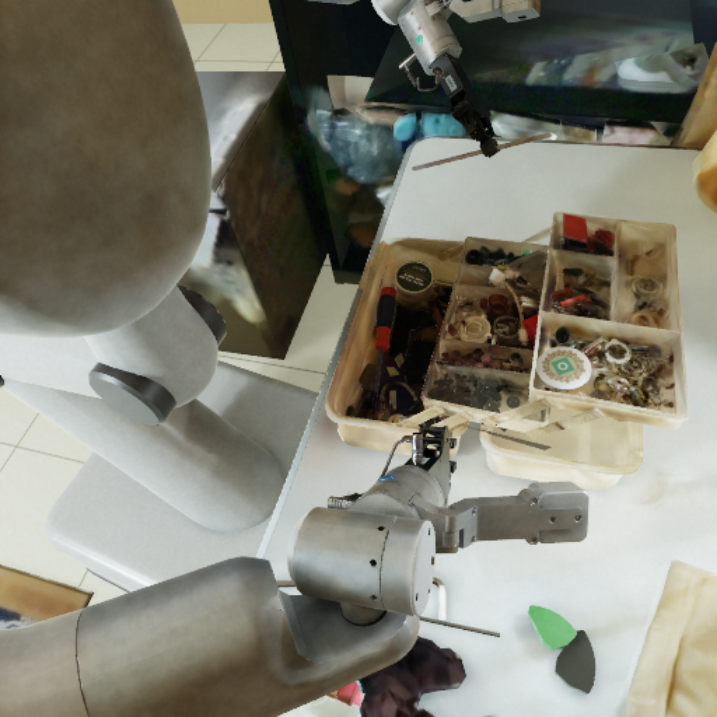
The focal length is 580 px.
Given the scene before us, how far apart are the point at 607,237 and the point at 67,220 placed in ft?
2.129

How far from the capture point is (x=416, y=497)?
17.08 inches

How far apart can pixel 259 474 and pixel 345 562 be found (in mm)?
712

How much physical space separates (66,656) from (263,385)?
0.911 meters

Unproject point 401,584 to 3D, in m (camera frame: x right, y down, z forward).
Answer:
(0.025, 0.133, 0.344)

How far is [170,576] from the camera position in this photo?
1.006 metres

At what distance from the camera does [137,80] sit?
0.444 metres

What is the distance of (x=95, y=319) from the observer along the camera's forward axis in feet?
1.604

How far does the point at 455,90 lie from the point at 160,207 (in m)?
0.487

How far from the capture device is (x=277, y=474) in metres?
1.077

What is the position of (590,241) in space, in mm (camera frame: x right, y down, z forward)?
(310, -156, 782)

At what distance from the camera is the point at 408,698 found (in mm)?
642

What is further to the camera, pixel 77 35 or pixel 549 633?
pixel 549 633

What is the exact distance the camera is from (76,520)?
1.091 m

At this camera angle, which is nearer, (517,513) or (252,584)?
(252,584)

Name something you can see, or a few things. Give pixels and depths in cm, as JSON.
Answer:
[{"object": "white round badge", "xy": [551, 366], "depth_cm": 66.3}, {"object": "beige organizer box", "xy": [594, 455], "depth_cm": 78.2}]

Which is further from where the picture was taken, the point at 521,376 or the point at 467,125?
the point at 467,125

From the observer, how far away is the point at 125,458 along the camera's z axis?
0.947m
